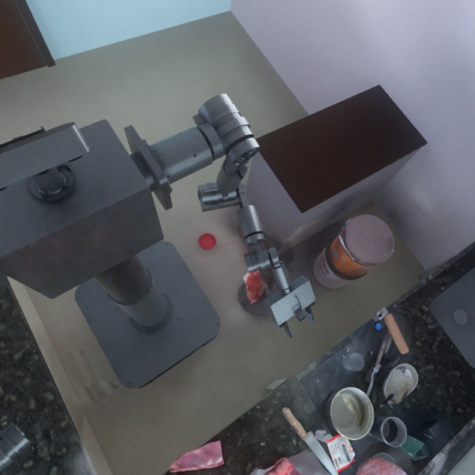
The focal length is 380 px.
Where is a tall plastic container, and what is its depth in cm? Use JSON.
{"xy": [340, 256], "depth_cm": 212.0}
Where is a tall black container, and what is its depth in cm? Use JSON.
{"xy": [389, 434], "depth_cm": 150.7}
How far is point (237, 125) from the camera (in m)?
0.857
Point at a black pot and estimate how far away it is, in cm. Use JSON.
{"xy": [354, 407], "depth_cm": 157.3}
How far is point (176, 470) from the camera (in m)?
1.342
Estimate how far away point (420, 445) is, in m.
1.539
